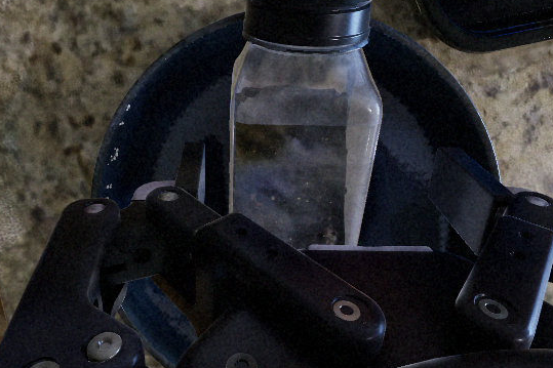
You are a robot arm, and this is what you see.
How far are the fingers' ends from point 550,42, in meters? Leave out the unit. 0.183
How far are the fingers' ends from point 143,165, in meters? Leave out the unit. 0.095
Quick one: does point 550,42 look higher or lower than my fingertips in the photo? higher
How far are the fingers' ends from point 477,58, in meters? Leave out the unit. 0.146
